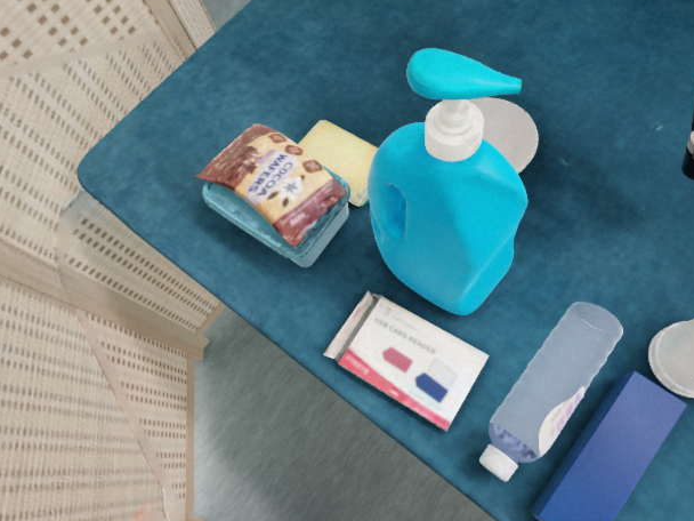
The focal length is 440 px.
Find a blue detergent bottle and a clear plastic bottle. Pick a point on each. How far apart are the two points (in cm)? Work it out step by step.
Blue detergent bottle: pixel (456, 254), depth ≈ 35.9 cm
Clear plastic bottle: pixel (525, 418), depth ≈ 39.2 cm
Gap across the image ≈ 15.7 cm
Depth gap = 39.2 − 35.9 = 3.3 cm
Distance = √(gap across the image² + depth gap²) = √(15.7² + 3.3²) = 16.0 cm
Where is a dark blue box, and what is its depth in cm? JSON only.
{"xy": [600, 472], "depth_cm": 38.6}
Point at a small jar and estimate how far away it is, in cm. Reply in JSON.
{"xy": [691, 168], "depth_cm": 41.2}
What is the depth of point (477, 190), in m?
0.301
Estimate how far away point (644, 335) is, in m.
0.459
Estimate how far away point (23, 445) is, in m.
0.689
